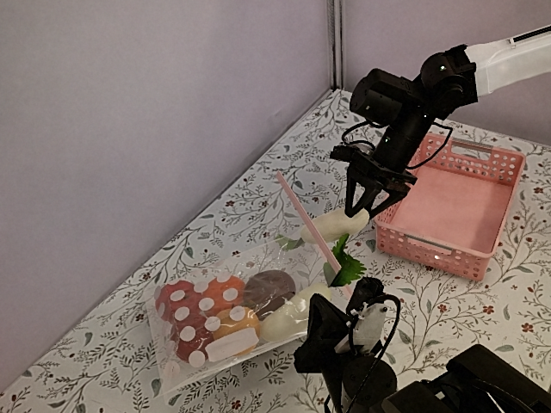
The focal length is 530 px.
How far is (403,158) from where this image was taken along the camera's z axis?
0.815 meters

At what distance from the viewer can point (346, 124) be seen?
51.44 inches

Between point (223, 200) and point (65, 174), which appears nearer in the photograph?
point (65, 174)

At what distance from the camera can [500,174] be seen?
3.551 feet

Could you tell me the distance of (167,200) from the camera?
3.483ft

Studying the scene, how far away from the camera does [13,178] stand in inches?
29.82

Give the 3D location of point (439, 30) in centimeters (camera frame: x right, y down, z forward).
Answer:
(37.9, -40.7, 123.3)

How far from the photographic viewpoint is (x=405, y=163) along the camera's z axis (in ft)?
2.673

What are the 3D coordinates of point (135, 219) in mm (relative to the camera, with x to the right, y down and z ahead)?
(-262, 25, 1001)

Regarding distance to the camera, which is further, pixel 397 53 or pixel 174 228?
pixel 397 53

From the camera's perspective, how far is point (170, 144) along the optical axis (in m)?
1.015

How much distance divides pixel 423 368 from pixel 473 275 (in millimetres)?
198

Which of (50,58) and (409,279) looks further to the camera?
(409,279)

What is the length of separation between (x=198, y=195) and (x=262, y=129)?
24.2cm

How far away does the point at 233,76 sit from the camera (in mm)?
1107

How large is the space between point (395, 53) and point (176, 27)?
631 mm

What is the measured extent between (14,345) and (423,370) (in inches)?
25.49
